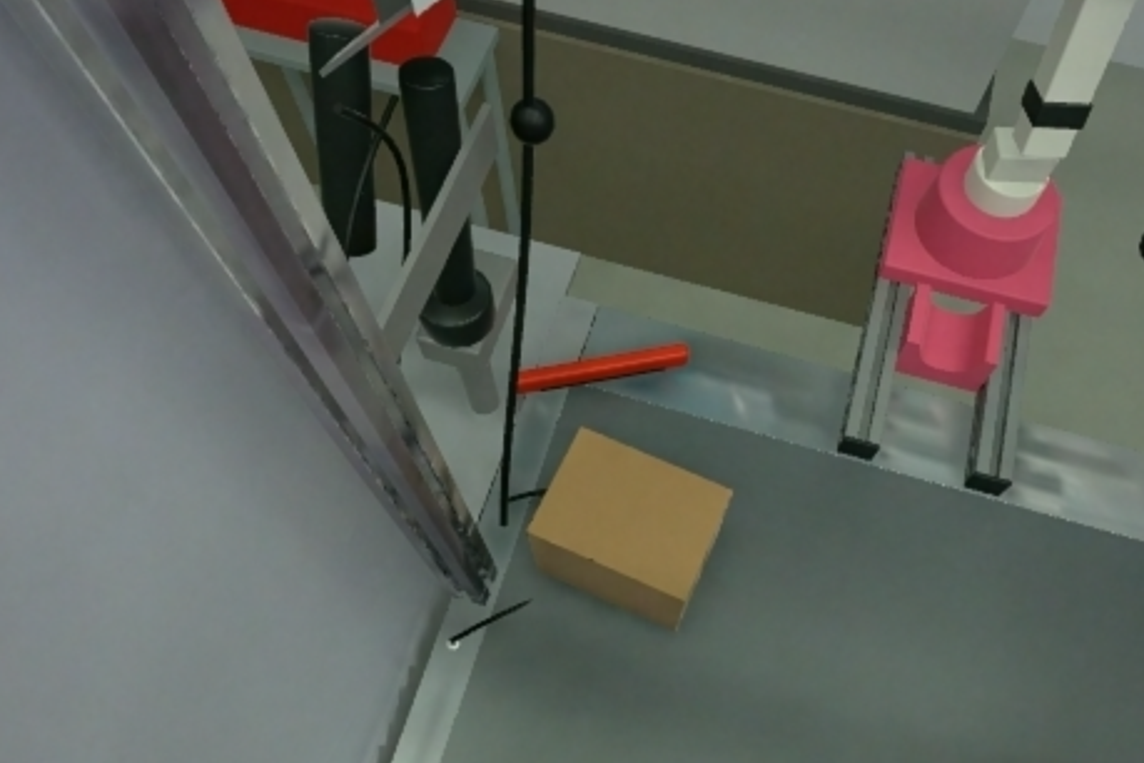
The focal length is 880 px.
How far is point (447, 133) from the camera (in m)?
0.482
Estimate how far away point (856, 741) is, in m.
0.640
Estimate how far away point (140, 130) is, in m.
0.224
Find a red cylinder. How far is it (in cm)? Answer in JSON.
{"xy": [609, 370], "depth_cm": 73.3}
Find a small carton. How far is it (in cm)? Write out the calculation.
Pixel: (661, 519)
Endpoints: (546, 493), (704, 561)
Apparent size = √((704 - 546)² + (561 - 493)²) = 172 px
Real size ≈ 11.7 cm
Depth = focal length · real size / apparent size = 880 · 11.7 / 172 = 59.9 cm
